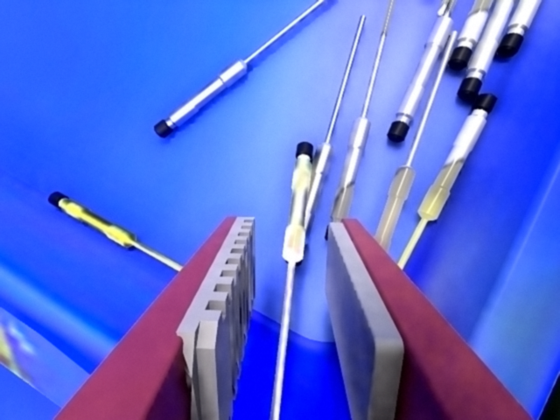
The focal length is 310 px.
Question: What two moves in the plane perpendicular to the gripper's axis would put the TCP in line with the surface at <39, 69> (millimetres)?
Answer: 115 to the left, then 53 up

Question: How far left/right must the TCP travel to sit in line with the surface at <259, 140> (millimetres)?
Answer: 12 to the left

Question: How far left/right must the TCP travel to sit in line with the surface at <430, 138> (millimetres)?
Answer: 46 to the right

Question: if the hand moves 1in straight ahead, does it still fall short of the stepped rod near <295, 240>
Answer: No

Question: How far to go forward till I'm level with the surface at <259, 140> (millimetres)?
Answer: 49

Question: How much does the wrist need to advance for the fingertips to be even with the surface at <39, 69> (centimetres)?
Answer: 8.3

